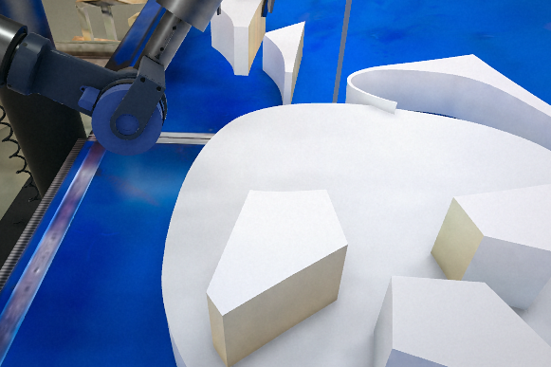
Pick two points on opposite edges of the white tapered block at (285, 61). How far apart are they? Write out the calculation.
Real size ≈ 10.7 cm
Edges: (262, 60), (300, 63)
Apparent size = √((300 − 262)² + (63 − 60)²) = 38 px
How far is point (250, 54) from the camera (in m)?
0.93
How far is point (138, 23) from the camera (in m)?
1.14
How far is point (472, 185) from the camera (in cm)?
69.9
